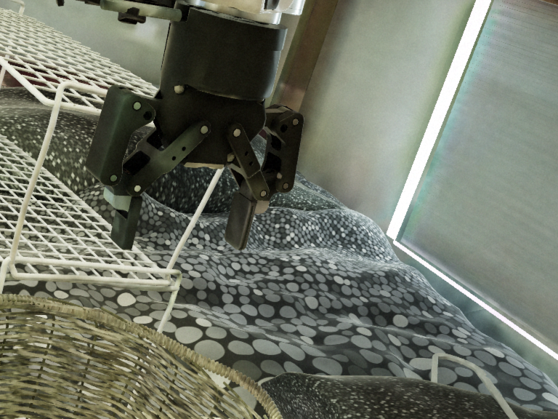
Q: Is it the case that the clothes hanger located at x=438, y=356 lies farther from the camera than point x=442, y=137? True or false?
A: False.
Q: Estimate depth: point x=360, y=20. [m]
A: 2.32 m.
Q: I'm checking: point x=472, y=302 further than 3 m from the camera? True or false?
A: False.
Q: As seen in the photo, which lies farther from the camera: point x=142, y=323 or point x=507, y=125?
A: Point x=507, y=125.
